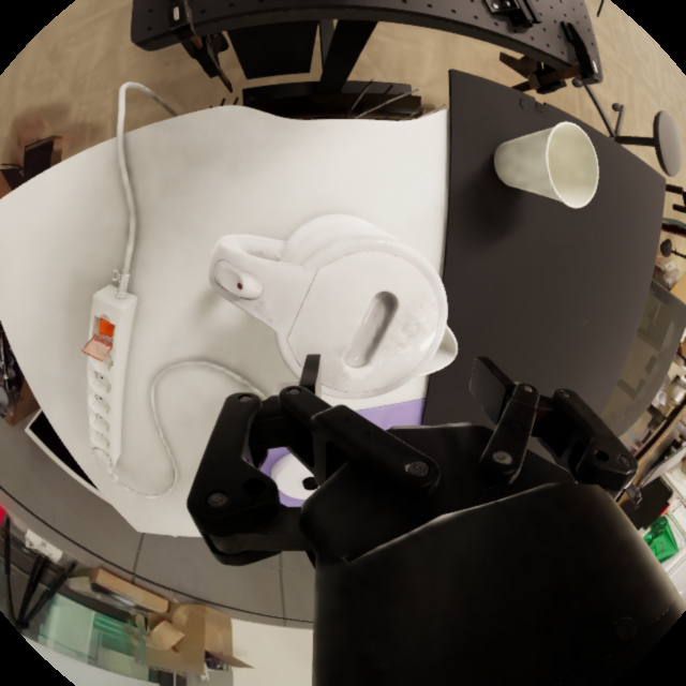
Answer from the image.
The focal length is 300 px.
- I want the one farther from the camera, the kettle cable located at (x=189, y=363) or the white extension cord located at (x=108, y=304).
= kettle cable
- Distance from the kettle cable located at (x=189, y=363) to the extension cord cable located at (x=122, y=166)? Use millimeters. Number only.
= 258
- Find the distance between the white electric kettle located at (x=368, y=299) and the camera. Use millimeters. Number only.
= 183
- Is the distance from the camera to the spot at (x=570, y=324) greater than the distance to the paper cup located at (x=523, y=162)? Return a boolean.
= True
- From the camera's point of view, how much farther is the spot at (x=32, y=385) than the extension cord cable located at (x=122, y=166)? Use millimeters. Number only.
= 102
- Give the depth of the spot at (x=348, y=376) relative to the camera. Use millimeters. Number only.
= 210
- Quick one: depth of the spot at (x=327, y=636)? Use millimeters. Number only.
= 33
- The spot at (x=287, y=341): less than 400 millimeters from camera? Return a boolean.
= True
